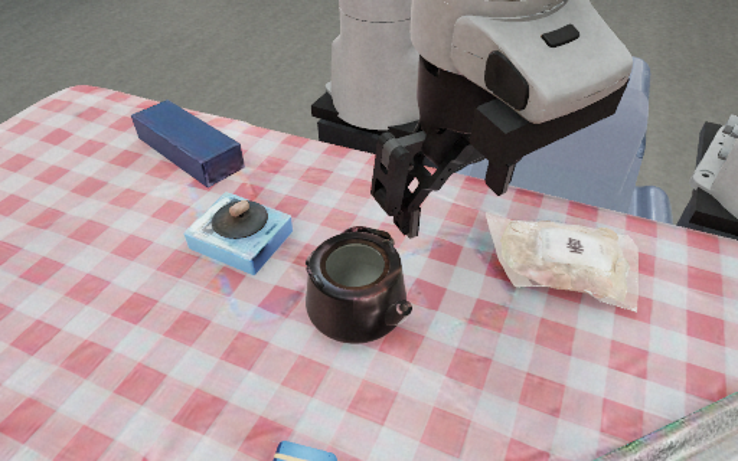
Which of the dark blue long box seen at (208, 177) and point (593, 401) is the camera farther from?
The dark blue long box seen at (208, 177)
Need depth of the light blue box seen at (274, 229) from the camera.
549 millimeters
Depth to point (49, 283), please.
532 millimeters
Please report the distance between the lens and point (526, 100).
264 millimeters
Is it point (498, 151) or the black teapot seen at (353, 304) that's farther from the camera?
The black teapot seen at (353, 304)
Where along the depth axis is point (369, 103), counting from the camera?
693 millimeters
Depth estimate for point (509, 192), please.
626 millimeters
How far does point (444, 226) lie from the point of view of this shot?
584 millimeters
